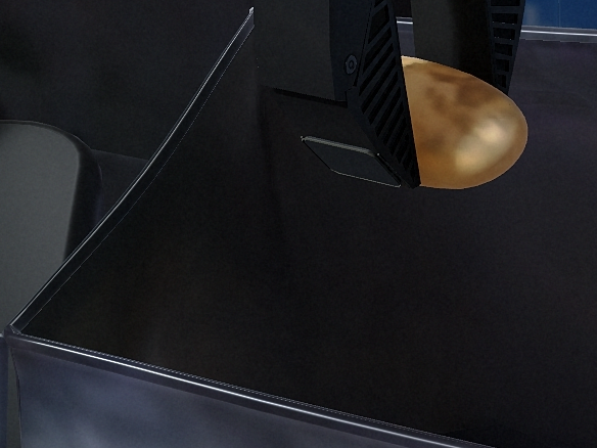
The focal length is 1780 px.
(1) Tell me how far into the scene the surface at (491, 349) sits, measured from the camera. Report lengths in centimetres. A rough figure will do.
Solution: ~83 cm
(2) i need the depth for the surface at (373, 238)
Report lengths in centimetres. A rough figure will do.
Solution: ~80 cm
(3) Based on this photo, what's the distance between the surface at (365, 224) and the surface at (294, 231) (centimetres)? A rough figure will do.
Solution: ~4 cm
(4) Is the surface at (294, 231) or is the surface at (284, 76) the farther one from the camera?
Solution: the surface at (294, 231)
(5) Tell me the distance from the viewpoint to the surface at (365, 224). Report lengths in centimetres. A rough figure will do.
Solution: ~79 cm
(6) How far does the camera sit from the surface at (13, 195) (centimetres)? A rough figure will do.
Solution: ~122 cm
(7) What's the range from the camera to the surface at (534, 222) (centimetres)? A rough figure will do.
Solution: ~79 cm
